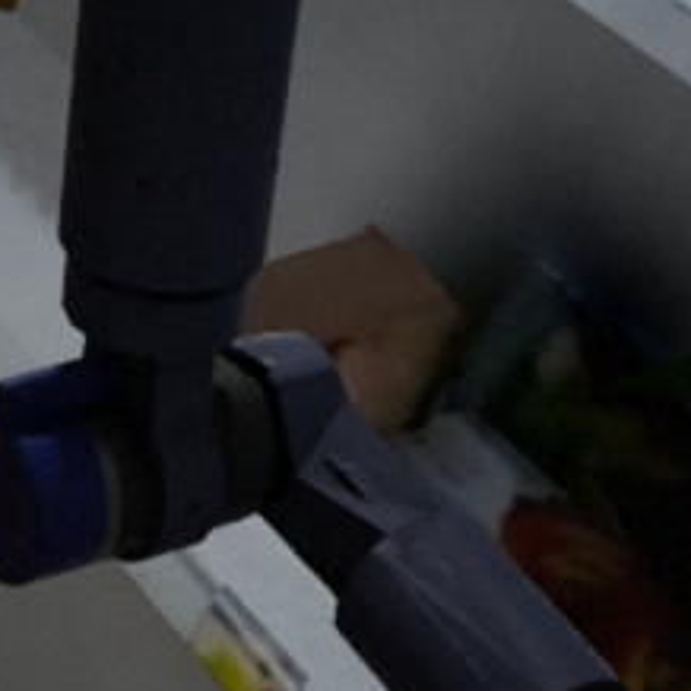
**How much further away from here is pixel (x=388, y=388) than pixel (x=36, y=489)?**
80.3 cm

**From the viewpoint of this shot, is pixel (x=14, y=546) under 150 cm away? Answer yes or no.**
yes

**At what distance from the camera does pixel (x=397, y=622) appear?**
101.4 cm

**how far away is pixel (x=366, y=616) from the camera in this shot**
102.4 cm

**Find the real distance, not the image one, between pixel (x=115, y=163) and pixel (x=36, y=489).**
11.9 cm

